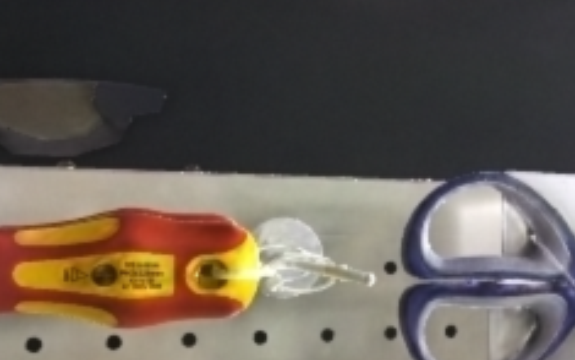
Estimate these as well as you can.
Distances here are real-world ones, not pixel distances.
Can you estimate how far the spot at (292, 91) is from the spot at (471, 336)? approx. 15.1cm
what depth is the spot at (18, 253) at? approx. 20.8cm
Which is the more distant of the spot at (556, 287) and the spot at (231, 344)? the spot at (231, 344)
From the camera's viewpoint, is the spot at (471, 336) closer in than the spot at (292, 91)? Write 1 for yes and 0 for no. 1
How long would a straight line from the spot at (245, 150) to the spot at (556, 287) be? approx. 18.3cm
